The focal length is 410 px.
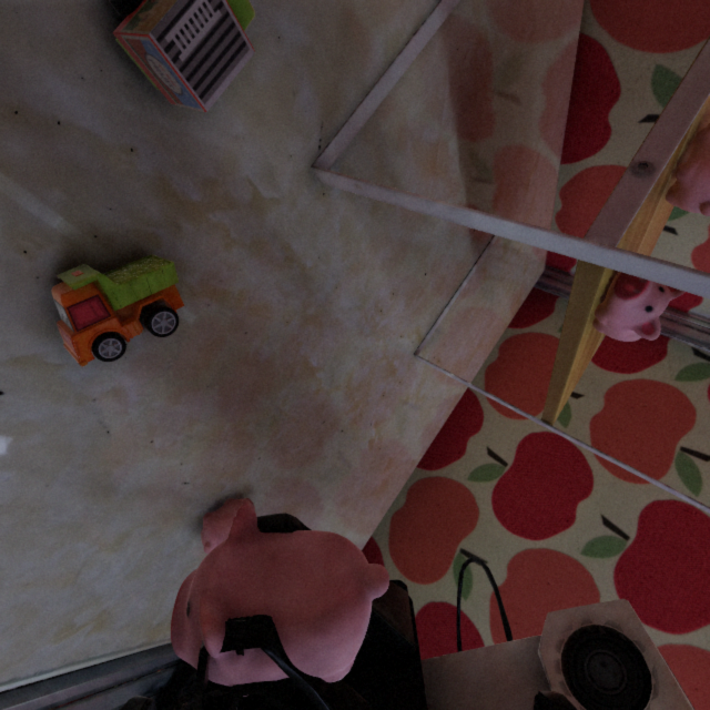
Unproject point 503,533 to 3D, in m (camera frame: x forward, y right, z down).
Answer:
(0.698, 0.251, 0.302)

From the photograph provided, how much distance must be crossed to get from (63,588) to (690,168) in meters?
0.397

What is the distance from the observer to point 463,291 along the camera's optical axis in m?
0.513

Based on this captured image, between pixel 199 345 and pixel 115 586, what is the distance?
0.569ft

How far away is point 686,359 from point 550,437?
269 mm

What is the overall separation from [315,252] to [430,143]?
135mm

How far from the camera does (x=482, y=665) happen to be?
145 mm

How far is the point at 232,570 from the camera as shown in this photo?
91 millimetres

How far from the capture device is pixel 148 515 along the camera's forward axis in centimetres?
26.1

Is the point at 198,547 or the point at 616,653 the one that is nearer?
the point at 616,653

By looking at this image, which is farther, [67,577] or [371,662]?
[67,577]

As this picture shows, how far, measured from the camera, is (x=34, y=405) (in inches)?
6.99

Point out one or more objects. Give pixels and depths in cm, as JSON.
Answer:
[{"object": "small pink pig toy", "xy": [260, 574], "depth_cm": 9.1}]

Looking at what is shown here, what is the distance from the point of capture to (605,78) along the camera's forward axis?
1.579 feet

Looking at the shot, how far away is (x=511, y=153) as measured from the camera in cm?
44.1

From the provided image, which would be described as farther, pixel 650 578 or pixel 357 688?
pixel 650 578

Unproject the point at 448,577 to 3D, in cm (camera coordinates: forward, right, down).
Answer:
(69.8, 15.9, 37.7)

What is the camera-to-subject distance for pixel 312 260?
0.894 ft
